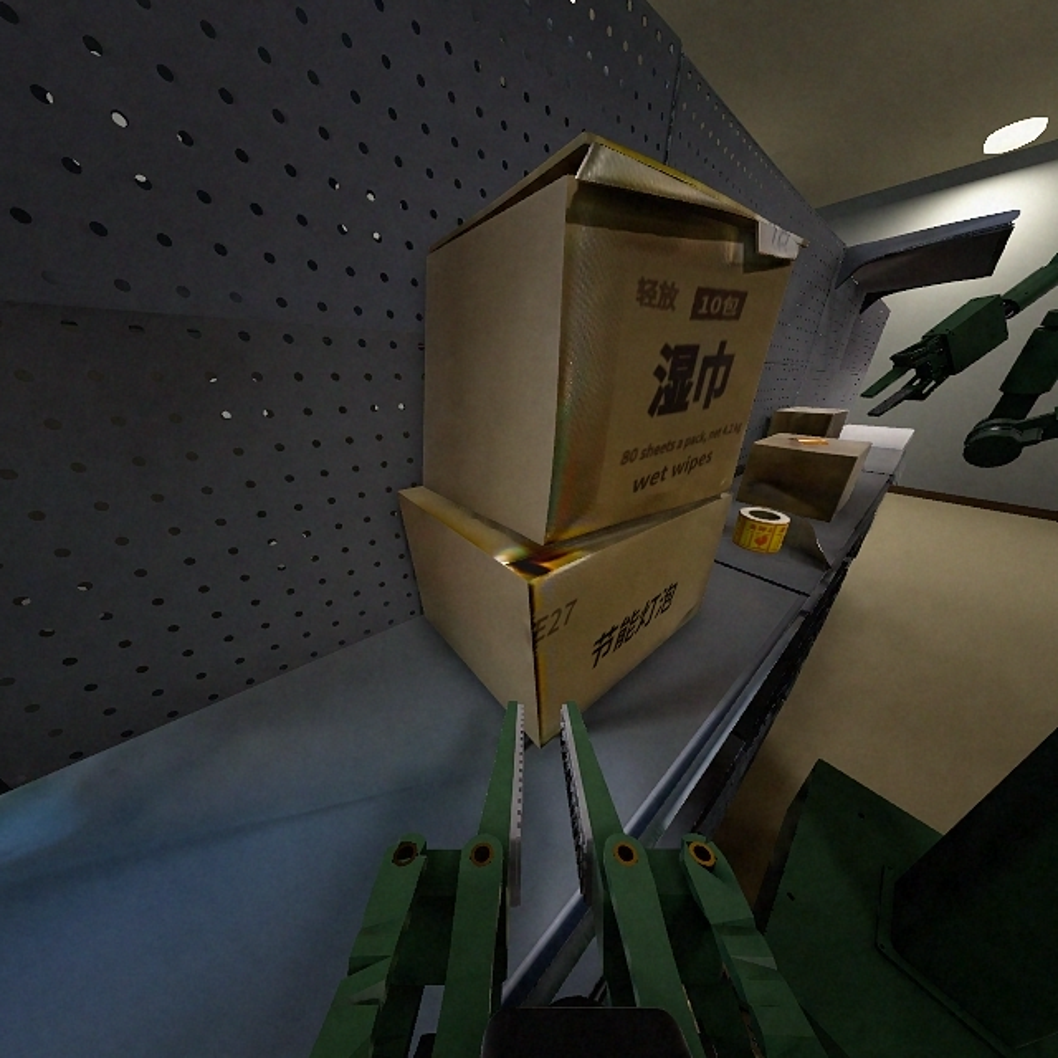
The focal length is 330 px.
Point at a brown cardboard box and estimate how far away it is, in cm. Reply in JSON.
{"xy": [584, 409], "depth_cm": 17.6}
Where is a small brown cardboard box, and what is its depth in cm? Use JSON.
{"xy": [792, 481], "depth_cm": 64.8}
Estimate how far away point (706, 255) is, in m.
0.188
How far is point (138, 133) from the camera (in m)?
0.174
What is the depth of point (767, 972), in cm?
6.3
